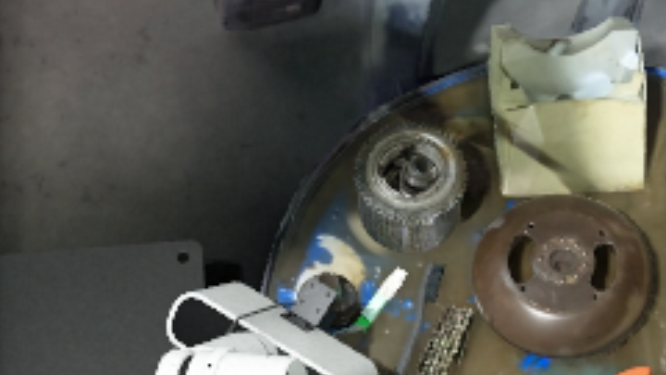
Could you work out the distance between point 503,37 and the brown drum at 523,320?
0.28m
Estimate depth: the brown drum at 523,320.
2.41m
Give the depth of point 523,215 relative to the camera.
2.46m
What is the distance between the camera and point 328,223?
2.50m
how far away is point 636,126 from the camera in this shot
2.50m
Find the depth of point 525,106.
2.49m
